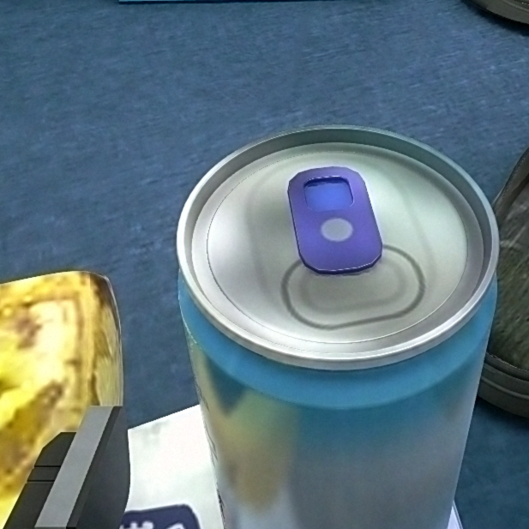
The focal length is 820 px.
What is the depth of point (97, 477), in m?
0.144
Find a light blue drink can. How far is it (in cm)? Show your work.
Position in the image: (366, 280)
Opposite edges: (192, 368), (481, 368)
Size in pixels = 481 - 192 = 289 px
Physical size ≈ 4.9 cm
Depth = focal length * physical size / size in pixels = 820 * 4.9 / 289 = 13.9 cm
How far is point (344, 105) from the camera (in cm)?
50.4
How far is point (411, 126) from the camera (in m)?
0.491
